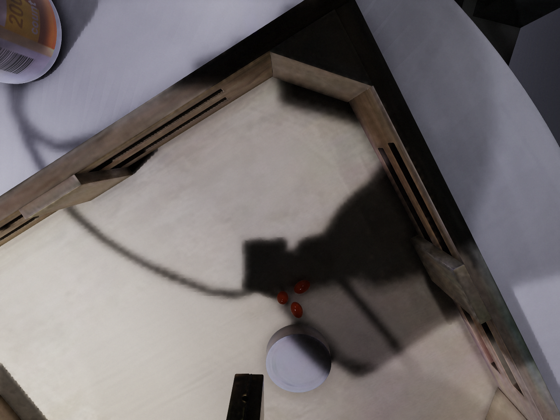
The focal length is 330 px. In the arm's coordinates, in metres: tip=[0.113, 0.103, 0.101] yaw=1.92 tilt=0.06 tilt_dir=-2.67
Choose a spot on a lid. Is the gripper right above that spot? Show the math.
Lid: at (306, 358)
Where the gripper would land: (259, 315)
Error right in the image ≈ 0.028 m
Error up in the image ≈ -0.022 m
Image right, in the arm's axes = (cos(yaw), sin(yaw)) = (cos(1.92), sin(1.92)) = (-0.342, 0.940)
Image up, in the arm's axes = (-sin(yaw), cos(yaw)) = (-0.940, -0.342)
Move = error right × image right + error up × image up = 0.028 × (-0.342, 0.940) + (-0.022) × (-0.940, -0.342) = (0.011, 0.034) m
Goal = tip + move = (0.113, 0.103) + (0.011, 0.034) = (0.124, 0.137) m
Distance to move = √(0.011² + 0.034²) = 0.036 m
Lined up (within 0.02 m)? 0.036 ≥ 0.02, so no
